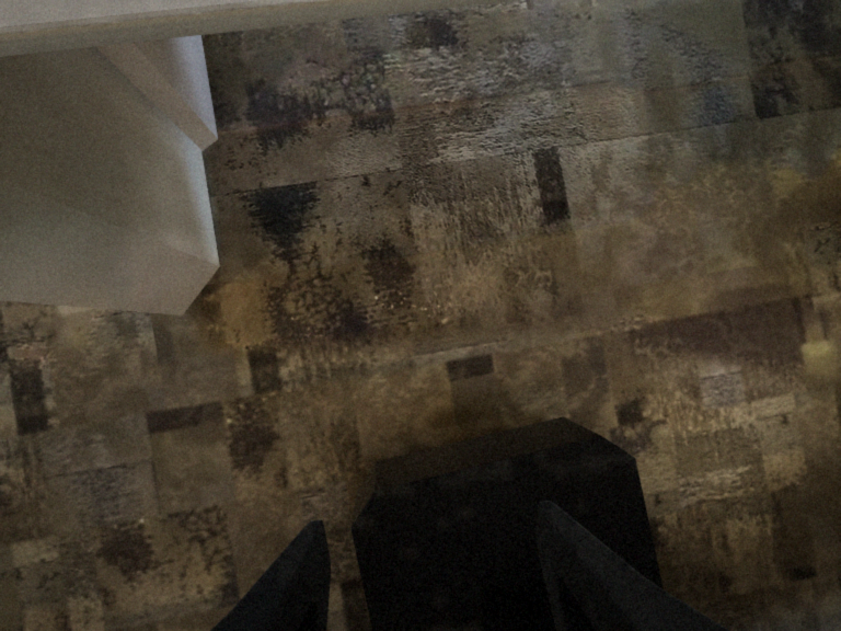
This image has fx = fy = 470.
Query: Advance the TCP 240 millimeters along its approach direction: would it remain short of the spot at pixel <61, 12>?
A) Yes
B) No
Result: B
Query: What about the spot at pixel <207, 2>, within 300 millimeters of the jaw tips?
A) Yes
B) No
Result: A
Query: How far does the spot at pixel <61, 12> sit to either side of the jaws?
A) left: 121 millimeters
B) right: 121 millimeters
Result: A
Query: what move, relative to the hand itself, reaches the spot at pixel <34, 6>
A) left: 129 millimeters, up: 125 millimeters, forward: 111 millimeters
B) right: 129 millimeters, up: 125 millimeters, forward: 111 millimeters
C) left: 129 millimeters, down: 125 millimeters, forward: 111 millimeters
D) right: 129 millimeters, down: 125 millimeters, forward: 111 millimeters
Result: A
Query: Looking at the wrist camera feed, what's the up/down separation between the spot at pixel <61, 12> and the gripper's pointing line?
A) down: 123 millimeters
B) up: 123 millimeters
Result: B
